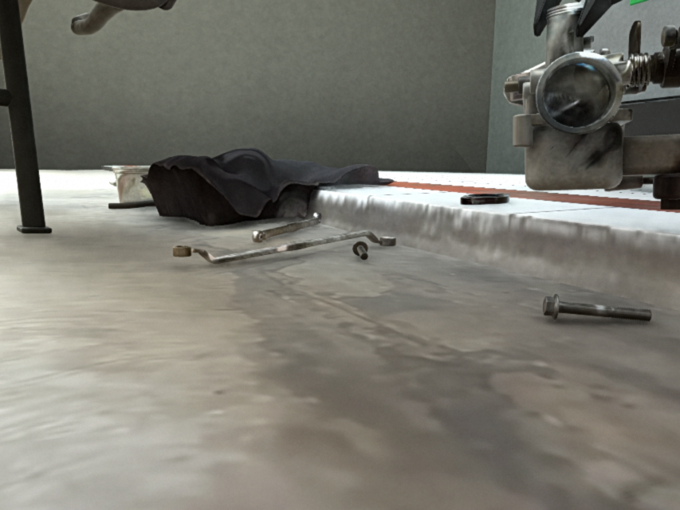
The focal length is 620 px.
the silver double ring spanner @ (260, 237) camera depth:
56.4 cm
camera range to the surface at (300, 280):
39.6 cm
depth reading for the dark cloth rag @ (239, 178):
70.1 cm
